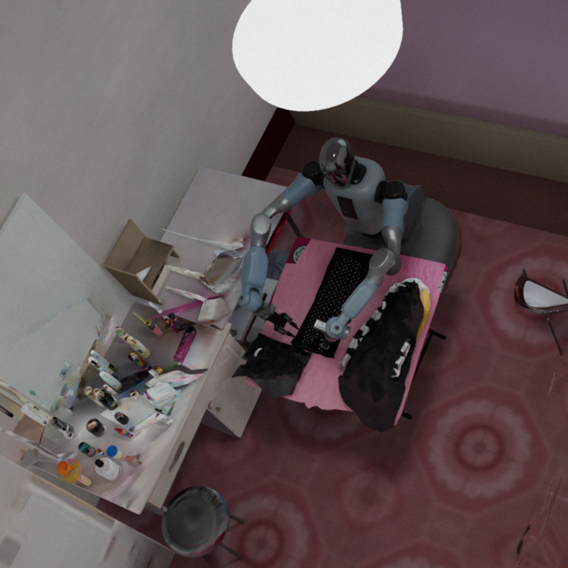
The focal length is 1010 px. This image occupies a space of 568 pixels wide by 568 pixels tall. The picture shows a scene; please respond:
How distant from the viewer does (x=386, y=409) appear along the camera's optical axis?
14.539ft

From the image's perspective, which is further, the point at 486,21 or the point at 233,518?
the point at 486,21

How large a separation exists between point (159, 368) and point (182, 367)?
4.19 inches

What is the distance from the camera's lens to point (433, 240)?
5097 millimetres

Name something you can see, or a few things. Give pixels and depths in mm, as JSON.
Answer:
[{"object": "round stool", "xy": [194, 517], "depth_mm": 4671}, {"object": "folded dark garment", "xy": [269, 360], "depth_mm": 4713}, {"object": "white bottle", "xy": [105, 470], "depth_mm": 4516}, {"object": "brown organiser", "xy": [125, 260], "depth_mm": 4804}, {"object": "black garment", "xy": [371, 369], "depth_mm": 4464}]

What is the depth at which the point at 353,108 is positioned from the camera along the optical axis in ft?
18.330

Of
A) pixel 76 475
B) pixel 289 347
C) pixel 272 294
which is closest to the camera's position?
pixel 76 475

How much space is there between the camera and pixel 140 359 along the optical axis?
4750mm

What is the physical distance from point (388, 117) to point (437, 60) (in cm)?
42.7

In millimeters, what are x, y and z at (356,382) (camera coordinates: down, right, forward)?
(436, 321, 4473)

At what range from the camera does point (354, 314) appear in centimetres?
429.6

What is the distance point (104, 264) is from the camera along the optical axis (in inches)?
184.48

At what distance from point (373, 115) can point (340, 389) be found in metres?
1.754

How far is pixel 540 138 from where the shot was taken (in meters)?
5.037

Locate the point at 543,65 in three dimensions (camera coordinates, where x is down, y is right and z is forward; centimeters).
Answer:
(-108.8, 128.9, 502.0)

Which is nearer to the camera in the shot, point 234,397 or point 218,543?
point 218,543

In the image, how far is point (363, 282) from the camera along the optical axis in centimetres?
431.8

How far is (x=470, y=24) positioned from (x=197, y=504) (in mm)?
2818
